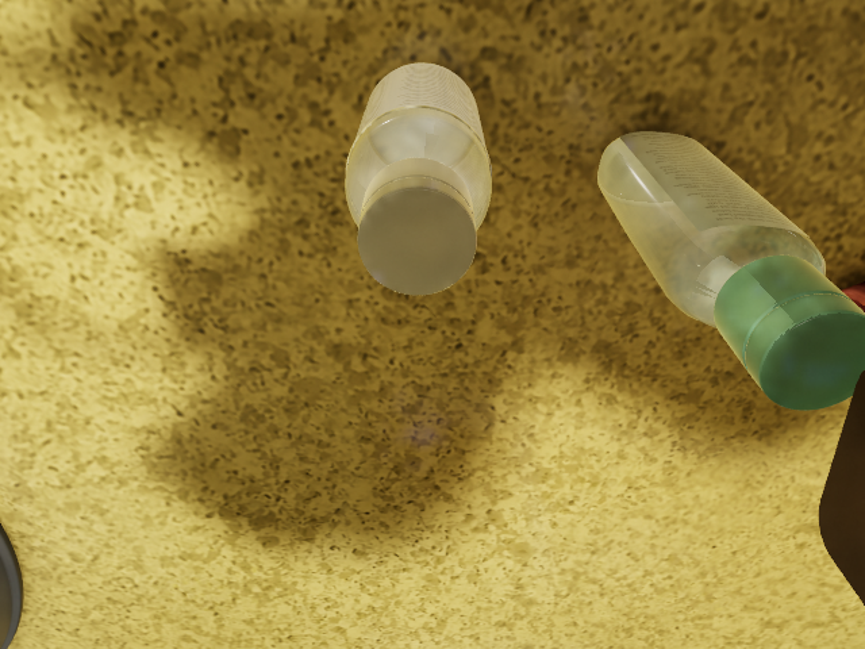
(1) End effector frame, image vertical: up or down toward the spot at pixel [248, 398]?
Solution: Down
(2) Say whether the spot at pixel [777, 149] is less than 10 inches from the pincer tips.
Solution: Yep
(3) Please estimate the fingertips' distance from the spot at pixel [837, 35]. Use inches. No need to be exact. Spell it out.
Solution: Eight inches
(4) Give the depth of the spot at pixel [248, 398] relative to the camera. Use inches. No need to be exact. Spell it out.
Solution: Eleven inches
(5) L/R offset to the spot at pixel [248, 398] from the tips in inches? No need to be exact. Spell it out.
Solution: Left three inches
